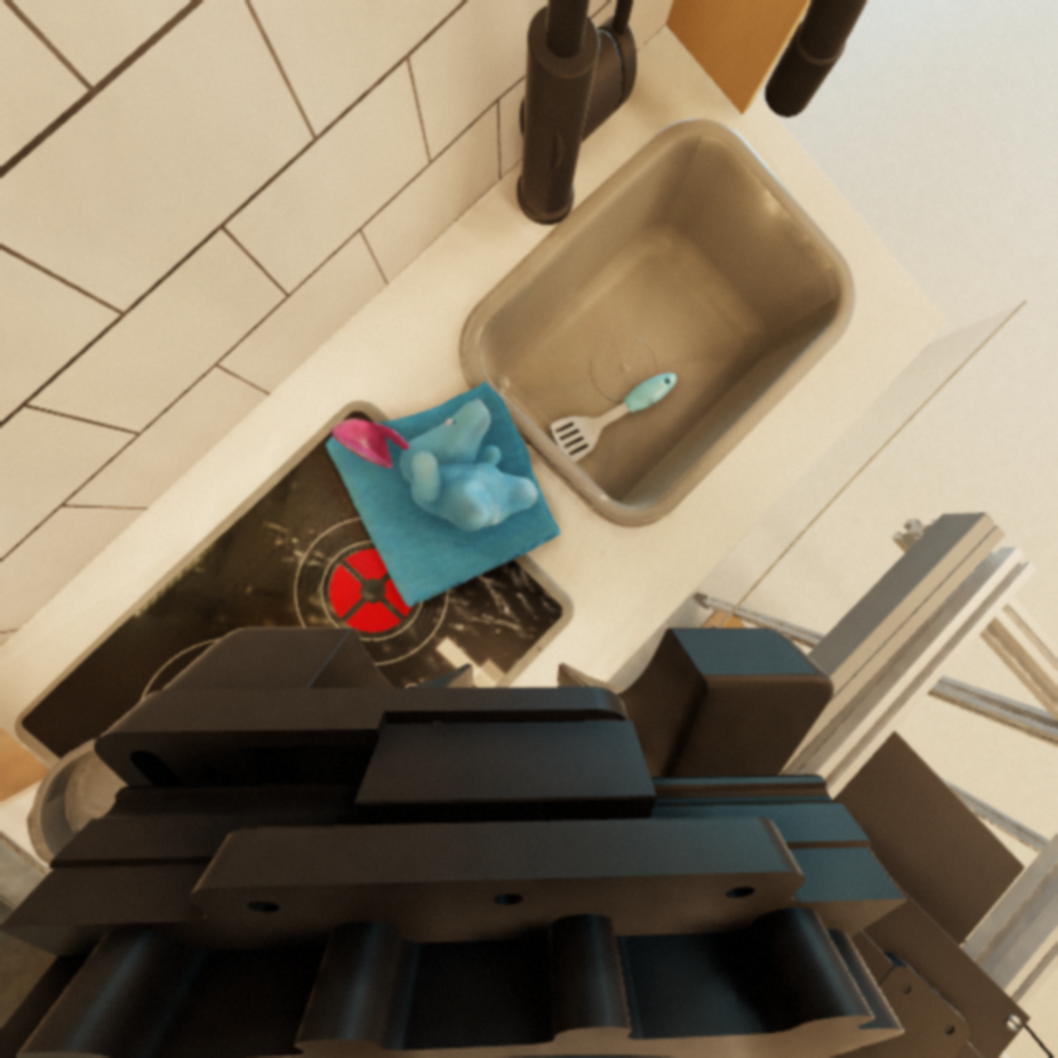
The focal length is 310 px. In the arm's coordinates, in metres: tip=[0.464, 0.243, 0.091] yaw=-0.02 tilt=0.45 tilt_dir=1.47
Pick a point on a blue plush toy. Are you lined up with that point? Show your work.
Blue plush toy: pixel (447, 470)
Where the gripper would land: (513, 636)
Error right in the image ~ -0.035 m
Error up in the image ~ 0.098 m
Image right, in the arm's axes = (cos(yaw), sin(yaw)) = (cos(-0.02), sin(-0.02)) = (1.000, -0.020)
Image up, in the arm's axes = (-sin(yaw), cos(yaw)) = (0.020, 1.000)
Move = error right * image right + error up * image up = -0.035 * (1.000, -0.020) + 0.098 * (0.020, 1.000) = (-0.033, 0.099) m
Target = tip + move = (0.464, 0.243) + (-0.033, 0.099) = (0.431, 0.342) m
Length of the move = sqrt((-0.033)**2 + 0.099**2) = 0.104 m
Lined up (within 0.02 m)? 0.104 >= 0.02, so no
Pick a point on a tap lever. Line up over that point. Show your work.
Tap lever: pixel (619, 32)
Where the gripper would land: (513, 636)
Error right in the image ~ 0.046 m
Error up in the image ~ 0.309 m
Image right, in the arm's axes = (cos(yaw), sin(yaw)) = (cos(-0.02), sin(-0.02)) = (1.000, -0.020)
Image up, in the arm's axes = (-sin(yaw), cos(yaw)) = (0.020, 1.000)
Move = error right * image right + error up * image up = 0.046 * (1.000, -0.020) + 0.309 * (0.020, 1.000) = (0.052, 0.308) m
Target = tip + move = (0.464, 0.243) + (0.052, 0.308) = (0.516, 0.551) m
Length of the move = sqrt(0.052**2 + 0.308**2) = 0.312 m
Already lined up (within 0.02 m)? 0.312 >= 0.02, so no
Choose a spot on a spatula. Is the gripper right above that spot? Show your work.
Spatula: pixel (638, 394)
Where the gripper would land: (513, 636)
Error right in the image ~ 0.105 m
Error up in the image ~ 0.183 m
Image right, in the arm's axes = (cos(yaw), sin(yaw)) = (cos(-0.02), sin(-0.02)) = (1.000, -0.020)
Image up, in the arm's axes = (-sin(yaw), cos(yaw)) = (0.020, 1.000)
Move = error right * image right + error up * image up = 0.105 * (1.000, -0.020) + 0.183 * (0.020, 1.000) = (0.109, 0.181) m
Target = tip + move = (0.464, 0.243) + (0.109, 0.181) = (0.573, 0.424) m
Length of the move = sqrt(0.109**2 + 0.181**2) = 0.211 m
Lined up (within 0.02 m)? 0.211 >= 0.02, so no
